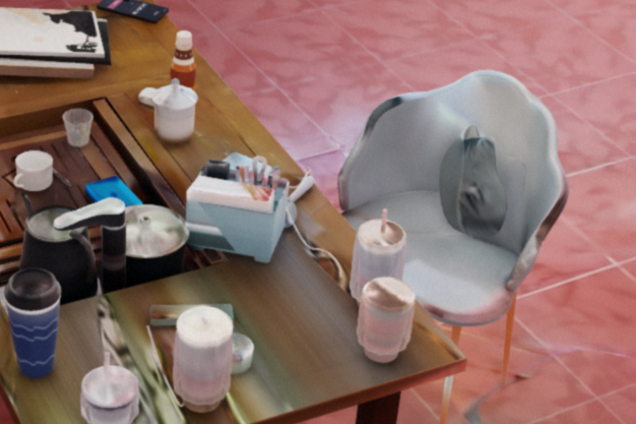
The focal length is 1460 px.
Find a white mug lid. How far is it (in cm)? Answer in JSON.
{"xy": [180, 99], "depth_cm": 306.7}
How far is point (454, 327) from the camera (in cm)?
326.8
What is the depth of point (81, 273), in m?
2.699
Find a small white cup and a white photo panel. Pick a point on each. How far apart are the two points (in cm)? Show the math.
Small white cup: at (34, 176), depth ~ 299.9 cm
White photo panel: at (63, 32), depth ~ 338.3 cm
Difference in the image plane ~ 34.2 cm
Depth difference = 338.3 - 299.9 = 38.4 cm
Total distance = sqrt(difference in the image plane**2 + depth difference**2) = sqrt(34.2**2 + 38.4**2) = 51.4 cm
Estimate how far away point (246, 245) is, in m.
2.783
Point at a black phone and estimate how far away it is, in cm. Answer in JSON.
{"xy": [128, 10], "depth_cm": 357.8}
